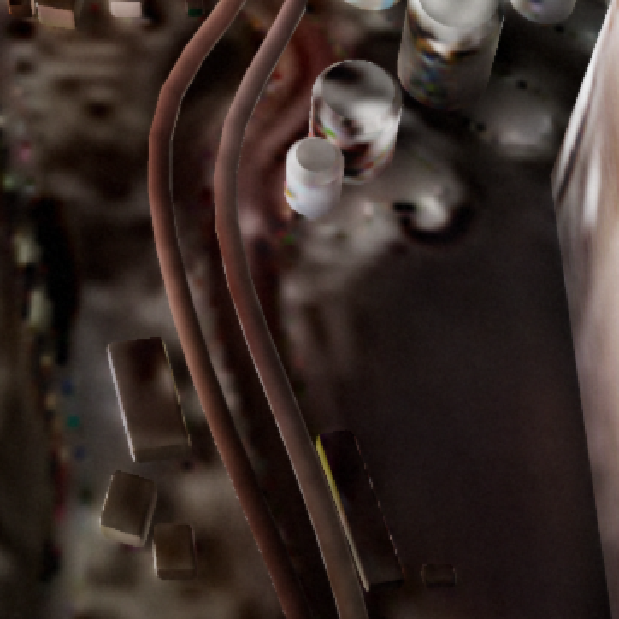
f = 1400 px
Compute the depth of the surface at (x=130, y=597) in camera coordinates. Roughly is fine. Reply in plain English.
Along the camera's viewing axis, the surface at (x=130, y=597) is 10 cm out.
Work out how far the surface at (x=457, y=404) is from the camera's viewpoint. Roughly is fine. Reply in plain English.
Relative to the camera, the surface at (x=457, y=404) sits at a depth of 11 cm.
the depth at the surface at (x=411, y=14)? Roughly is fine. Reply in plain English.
The surface at (x=411, y=14) has a depth from the camera of 11 cm.
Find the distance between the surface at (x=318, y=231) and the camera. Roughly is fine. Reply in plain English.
In camera coordinates, the surface at (x=318, y=231) has a depth of 11 cm.
